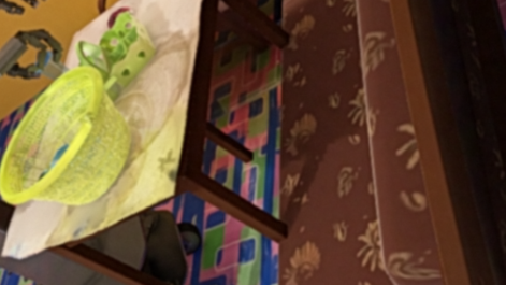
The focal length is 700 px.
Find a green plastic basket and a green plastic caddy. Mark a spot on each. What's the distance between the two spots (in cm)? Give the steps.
Green plastic basket: pixel (69, 76), depth ≈ 168.8 cm
Green plastic caddy: pixel (133, 39), depth ≈ 187.8 cm
Difference across the image ≈ 17.3 cm
Depth difference = 187.8 - 168.8 = 19.0 cm
Straight-line distance = sqrt(difference across the image^2 + depth difference^2) = sqrt(17.3^2 + 19.0^2) = 25.7 cm
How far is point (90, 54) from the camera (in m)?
1.906
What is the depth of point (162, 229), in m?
2.414
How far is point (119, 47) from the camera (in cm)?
187.9
